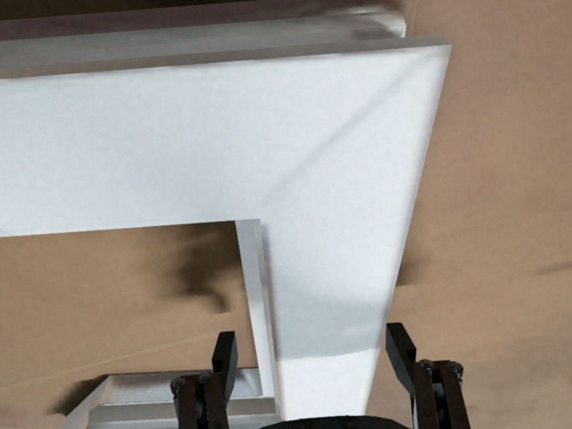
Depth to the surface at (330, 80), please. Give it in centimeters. 8.1
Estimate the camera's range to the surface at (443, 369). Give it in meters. 0.147
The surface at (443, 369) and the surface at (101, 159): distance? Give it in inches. 5.6
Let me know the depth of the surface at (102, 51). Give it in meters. 0.098
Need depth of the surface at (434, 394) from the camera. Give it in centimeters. 14.1
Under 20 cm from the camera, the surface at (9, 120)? Yes.
